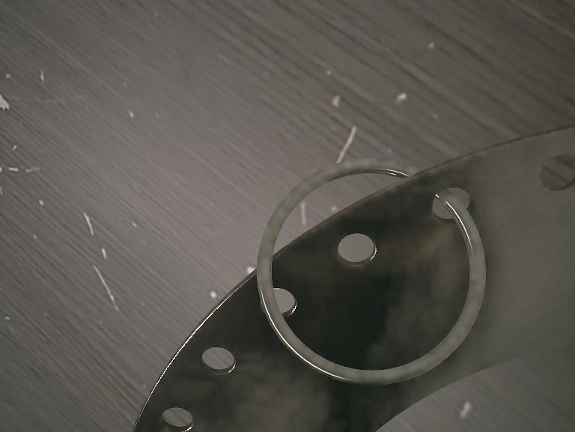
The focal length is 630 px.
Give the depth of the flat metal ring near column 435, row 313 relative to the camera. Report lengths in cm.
Roughly 7.4 centimeters

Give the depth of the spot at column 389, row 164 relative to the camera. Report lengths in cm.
Roughly 6.7 centimeters

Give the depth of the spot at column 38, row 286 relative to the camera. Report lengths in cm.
Roughly 27.7 centimeters

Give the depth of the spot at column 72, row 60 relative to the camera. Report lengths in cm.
Roughly 24.5 centimeters

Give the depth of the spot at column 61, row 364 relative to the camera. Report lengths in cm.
Roughly 28.0 centimeters

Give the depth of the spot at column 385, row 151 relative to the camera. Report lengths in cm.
Roughly 20.2 centimeters

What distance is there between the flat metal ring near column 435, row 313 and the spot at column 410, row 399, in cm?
Roughly 1.3 centimeters

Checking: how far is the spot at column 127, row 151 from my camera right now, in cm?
Roughly 24.3 centimeters

